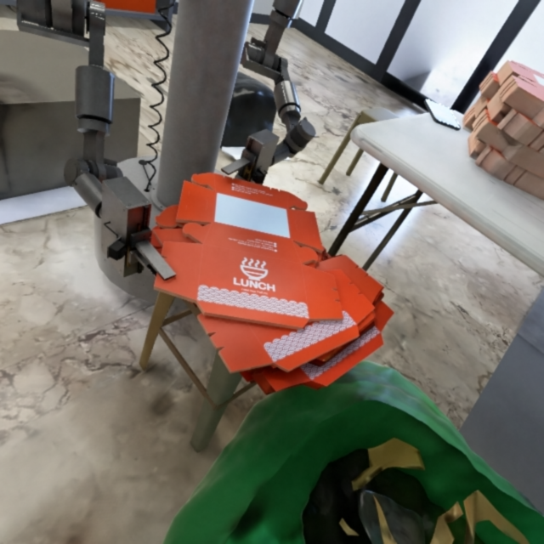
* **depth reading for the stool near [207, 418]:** 887 millimetres
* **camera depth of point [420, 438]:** 794 millimetres
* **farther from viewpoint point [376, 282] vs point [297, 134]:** Point [297, 134]
